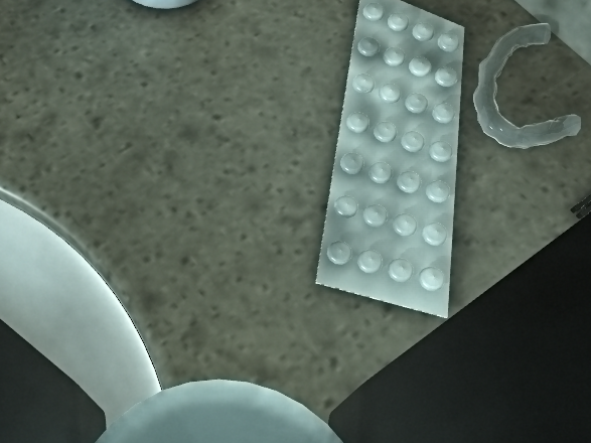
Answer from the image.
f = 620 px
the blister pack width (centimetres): 5.0
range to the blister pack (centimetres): 24.5
